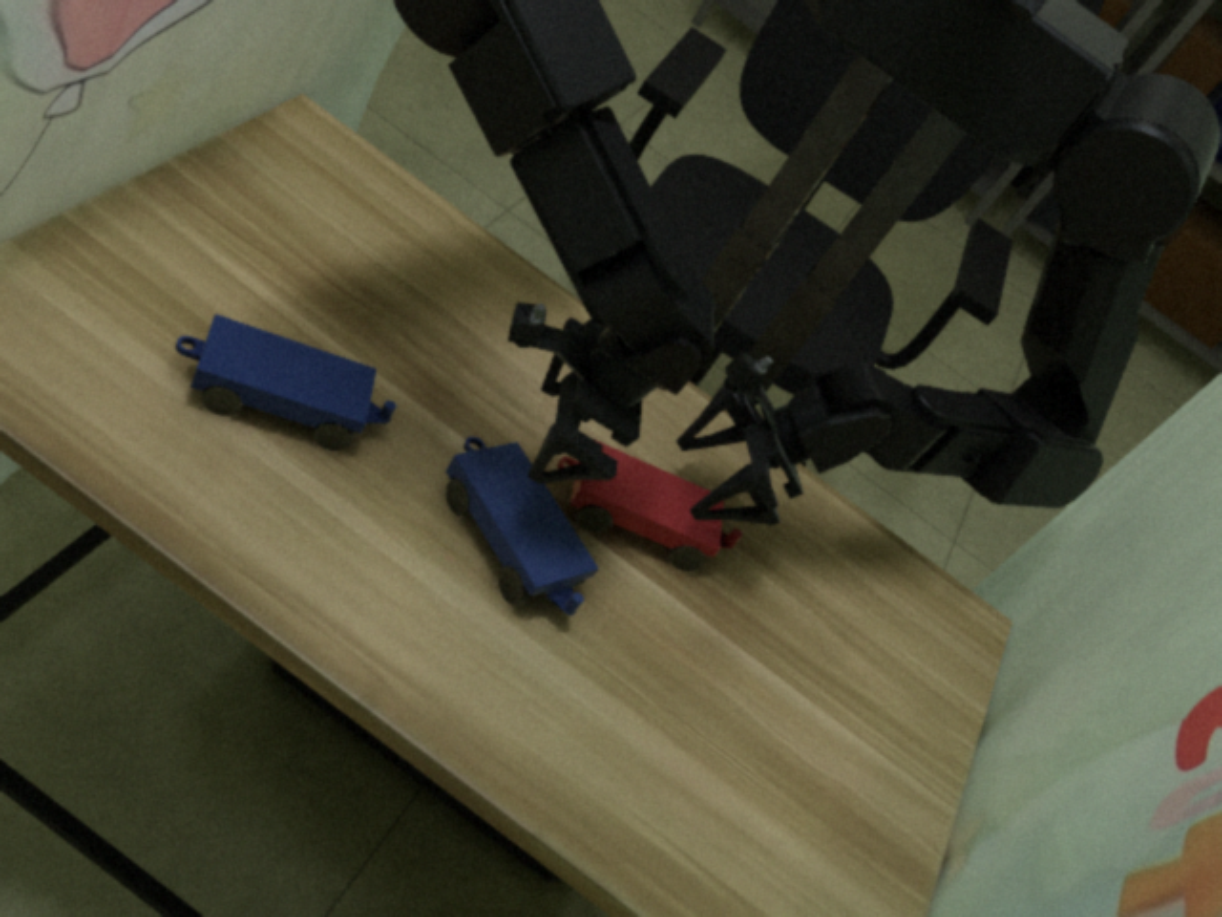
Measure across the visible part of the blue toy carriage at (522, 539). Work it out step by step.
Real span ≈ 18.9 cm
Endpoints: (464, 447), (571, 615)
Apparent span = √((571 − 464)² + (615 − 447)²) = 199 px
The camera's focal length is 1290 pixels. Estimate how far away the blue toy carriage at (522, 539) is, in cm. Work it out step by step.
Depth = focal length × real span / apparent span = 1290 × 18.9 / 199 = 122.5 cm
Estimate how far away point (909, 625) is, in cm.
135.7
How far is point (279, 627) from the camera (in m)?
1.01
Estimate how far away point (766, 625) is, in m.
1.26
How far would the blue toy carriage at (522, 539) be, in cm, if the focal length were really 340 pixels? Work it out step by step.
Depth = focal length × real span / apparent span = 340 × 18.9 / 199 = 32.3 cm
